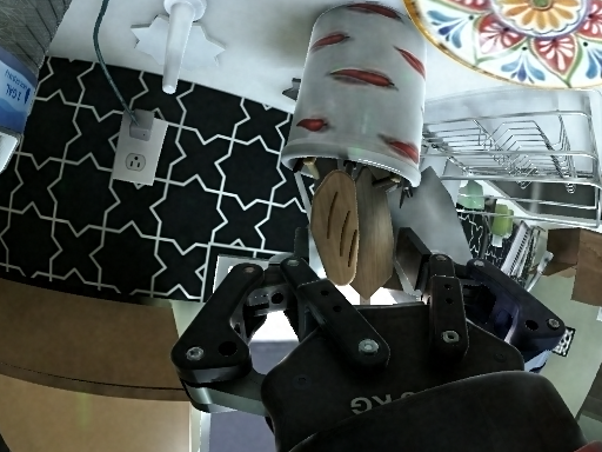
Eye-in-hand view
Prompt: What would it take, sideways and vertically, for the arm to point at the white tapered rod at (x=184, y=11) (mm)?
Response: 158 millimeters left; 200 millimeters up.

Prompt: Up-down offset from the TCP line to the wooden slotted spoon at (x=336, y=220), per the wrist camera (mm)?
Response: 3 millimeters up.

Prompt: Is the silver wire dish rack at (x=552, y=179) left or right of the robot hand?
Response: Right.

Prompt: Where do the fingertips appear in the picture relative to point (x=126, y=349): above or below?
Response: Above.

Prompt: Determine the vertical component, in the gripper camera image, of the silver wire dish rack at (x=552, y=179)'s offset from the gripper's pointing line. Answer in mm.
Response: 35 millimeters up.

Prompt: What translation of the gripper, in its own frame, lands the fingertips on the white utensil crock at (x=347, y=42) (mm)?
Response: 11 millimeters right; 144 millimeters up; 116 millimeters forward.

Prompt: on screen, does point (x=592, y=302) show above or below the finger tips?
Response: Below.

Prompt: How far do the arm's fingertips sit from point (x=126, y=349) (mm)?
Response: About 320 millimeters.

